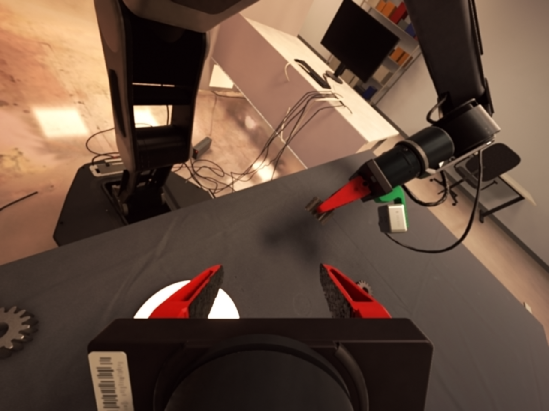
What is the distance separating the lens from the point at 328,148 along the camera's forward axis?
4.670 ft

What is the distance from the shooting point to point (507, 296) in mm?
744

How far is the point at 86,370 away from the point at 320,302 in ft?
1.08

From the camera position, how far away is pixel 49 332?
8.63 inches

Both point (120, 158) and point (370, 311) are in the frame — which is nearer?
point (370, 311)

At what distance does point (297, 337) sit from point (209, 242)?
1.028 feet

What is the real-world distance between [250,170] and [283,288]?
5.339ft

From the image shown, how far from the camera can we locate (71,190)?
32.63 inches

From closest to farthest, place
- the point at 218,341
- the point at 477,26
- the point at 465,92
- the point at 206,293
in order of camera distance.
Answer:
the point at 218,341 < the point at 206,293 < the point at 477,26 < the point at 465,92

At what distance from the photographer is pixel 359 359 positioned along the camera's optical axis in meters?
0.07

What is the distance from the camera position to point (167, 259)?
0.31 metres

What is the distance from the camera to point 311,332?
0.221 feet

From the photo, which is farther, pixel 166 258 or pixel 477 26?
pixel 477 26

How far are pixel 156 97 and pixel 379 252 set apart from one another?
0.67 meters

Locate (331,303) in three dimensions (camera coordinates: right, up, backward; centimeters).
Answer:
(3.4, -5.8, -12.3)

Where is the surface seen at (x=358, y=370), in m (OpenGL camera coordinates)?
(0.026, -0.051, -0.064)

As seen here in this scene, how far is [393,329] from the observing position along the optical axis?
2.70 inches
